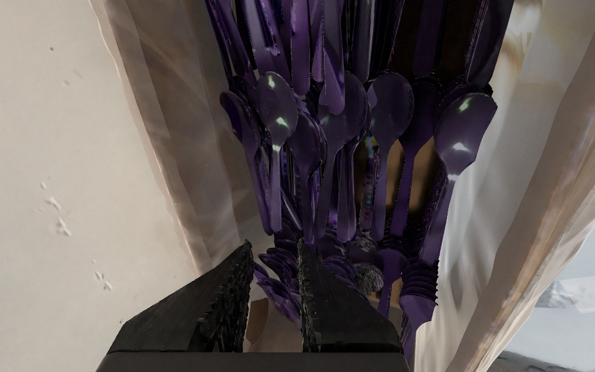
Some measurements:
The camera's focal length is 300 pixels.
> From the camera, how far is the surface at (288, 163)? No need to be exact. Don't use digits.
twelve inches
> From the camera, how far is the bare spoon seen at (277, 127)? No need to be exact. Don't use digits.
nine inches
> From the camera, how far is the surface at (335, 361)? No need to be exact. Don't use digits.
three inches
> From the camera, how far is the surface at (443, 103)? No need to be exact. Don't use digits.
seven inches
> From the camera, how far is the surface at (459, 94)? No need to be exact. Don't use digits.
seven inches
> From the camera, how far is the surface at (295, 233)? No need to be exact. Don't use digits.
thirteen inches
